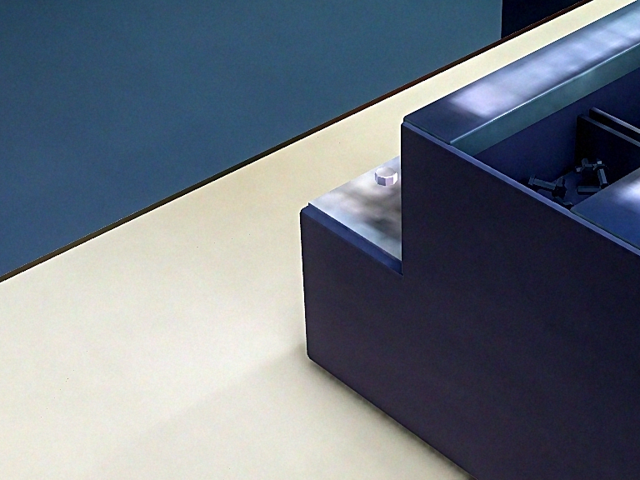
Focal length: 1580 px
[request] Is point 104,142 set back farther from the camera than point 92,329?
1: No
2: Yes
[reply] 2
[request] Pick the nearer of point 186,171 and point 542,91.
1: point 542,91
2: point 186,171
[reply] 1
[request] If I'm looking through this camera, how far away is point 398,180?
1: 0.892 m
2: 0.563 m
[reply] 2
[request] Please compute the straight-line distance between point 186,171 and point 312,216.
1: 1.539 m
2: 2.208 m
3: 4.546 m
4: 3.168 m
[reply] 1
